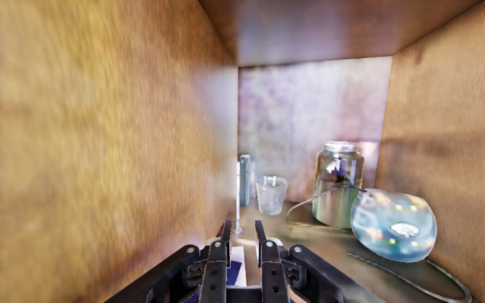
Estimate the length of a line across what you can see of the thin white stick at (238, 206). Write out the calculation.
Real span ≈ 13.9 cm
Endpoints: (238, 161), (238, 234)
Span in pixels = 234 − 161 = 73 px
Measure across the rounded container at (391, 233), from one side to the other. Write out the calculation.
Real span ≈ 10.1 cm
Endpoints: (386, 258), (399, 192)
Span in pixels = √((399 − 386)² + (258 − 192)²) = 67 px
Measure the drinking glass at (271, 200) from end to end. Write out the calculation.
Real span ≈ 9.4 cm
Endpoints: (271, 176), (271, 215)
Span in pixels = 215 − 176 = 39 px
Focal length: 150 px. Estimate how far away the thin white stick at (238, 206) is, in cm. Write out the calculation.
Depth = focal length × real span / span in pixels = 150 × 13.9 / 73 = 28.6 cm
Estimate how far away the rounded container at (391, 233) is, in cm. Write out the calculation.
Depth = focal length × real span / span in pixels = 150 × 10.1 / 67 = 22.6 cm
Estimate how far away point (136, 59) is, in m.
0.108
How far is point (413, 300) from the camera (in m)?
0.179
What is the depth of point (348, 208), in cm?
29.6
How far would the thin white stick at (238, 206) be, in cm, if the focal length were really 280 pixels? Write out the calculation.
Depth = focal length × real span / span in pixels = 280 × 13.9 / 73 = 53.3 cm
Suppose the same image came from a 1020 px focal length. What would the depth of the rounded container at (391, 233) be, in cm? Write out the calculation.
Depth = focal length × real span / span in pixels = 1020 × 10.1 / 67 = 153.8 cm
